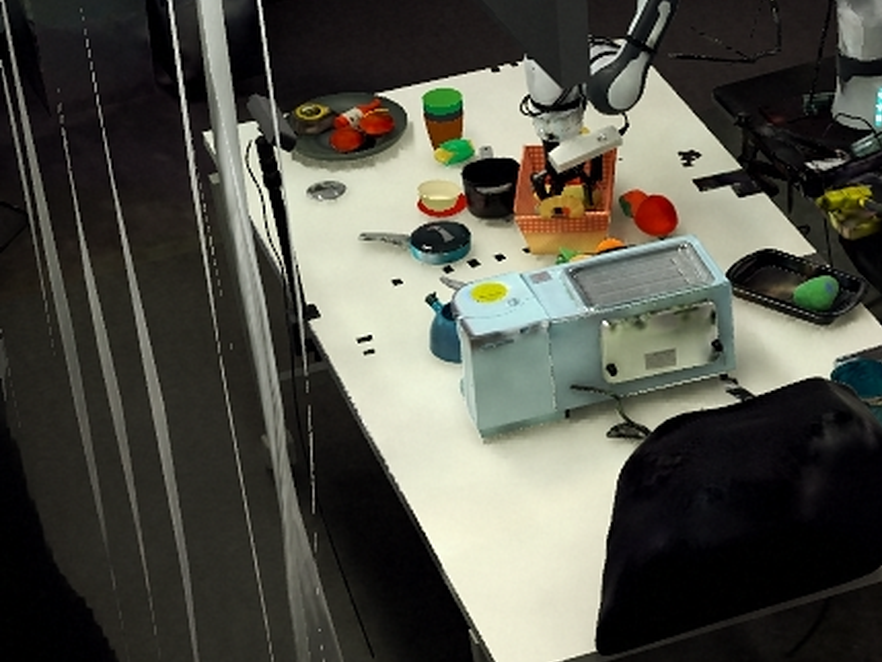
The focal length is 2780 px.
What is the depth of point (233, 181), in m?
3.358
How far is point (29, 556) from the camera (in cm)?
566.2
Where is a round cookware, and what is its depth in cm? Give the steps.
Pixel: (434, 243)
Edge pixels: (411, 242), (470, 232)
Size in pixels = sqrt((470 - 411)**2 + (242 - 232)**2) = 60 px
Actual size ~ 10.9 cm
Depth = focal length * actual size / size in pixels = 2780 * 10.9 / 60 = 505.0 cm
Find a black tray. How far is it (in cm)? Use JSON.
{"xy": [776, 288], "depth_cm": 496.6}
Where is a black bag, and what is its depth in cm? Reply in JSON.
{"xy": [755, 539], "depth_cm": 413.6}
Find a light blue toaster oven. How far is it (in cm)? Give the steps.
Pixel: (574, 344)
Edge pixels: (462, 363), (731, 299)
Size in pixels = sqrt((731 - 462)**2 + (363 - 299)**2) = 277 px
Actual size ~ 46.4 cm
Depth = focal length * actual size / size in pixels = 2780 * 46.4 / 277 = 465.7 cm
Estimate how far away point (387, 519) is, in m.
5.716
